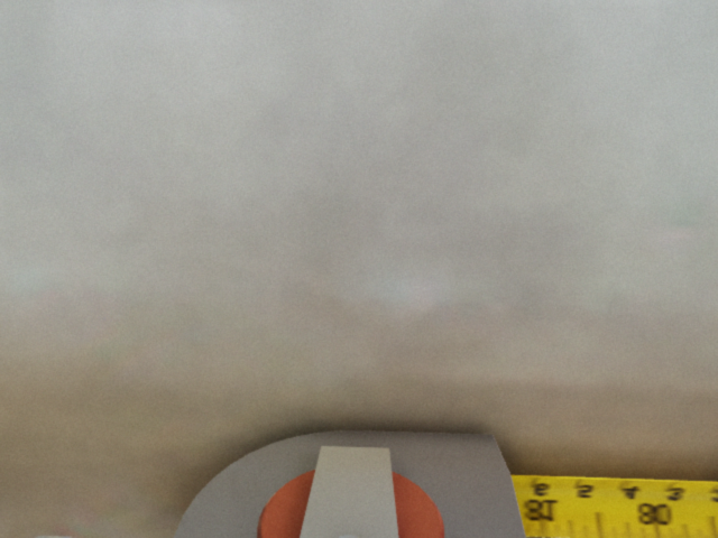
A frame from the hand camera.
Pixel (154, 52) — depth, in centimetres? around 10 centimeters
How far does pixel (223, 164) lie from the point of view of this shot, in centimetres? around 10 centimeters
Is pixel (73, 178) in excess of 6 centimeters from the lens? yes
